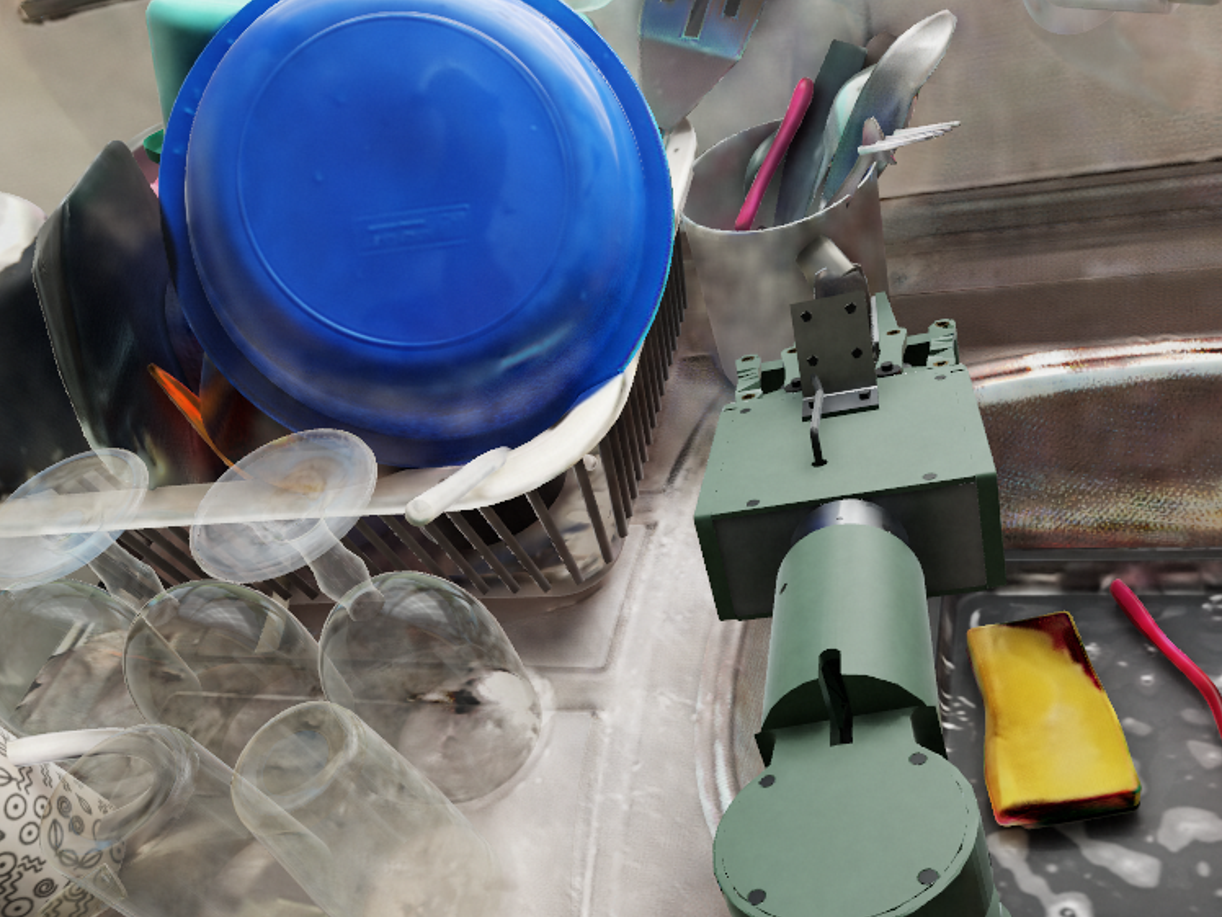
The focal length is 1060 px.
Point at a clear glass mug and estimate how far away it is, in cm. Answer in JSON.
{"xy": [129, 795], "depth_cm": 39.3}
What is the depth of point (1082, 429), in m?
0.572
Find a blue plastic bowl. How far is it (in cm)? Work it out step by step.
Position in the image: (322, 161)
Endpoints: (160, 214), (674, 214)
Apparent size = 674 - 160 = 514 px
True size: about 20.6 cm
Distance = focal length * true size / apparent size = 1060 * 20.6 / 514 = 42.5 cm
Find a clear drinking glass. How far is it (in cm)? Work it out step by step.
Position in the image: (482, 700)
Endpoints: (240, 460), (526, 761)
Apparent size = sqrt((526 - 240)^2 + (761 - 460)^2) = 415 px
True size: about 17.5 cm
Distance = focal length * true size / apparent size = 1060 * 17.5 / 415 = 44.7 cm
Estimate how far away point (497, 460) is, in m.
0.407
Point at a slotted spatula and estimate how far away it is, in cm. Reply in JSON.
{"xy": [672, 97], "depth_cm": 56.0}
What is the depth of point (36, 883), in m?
0.463
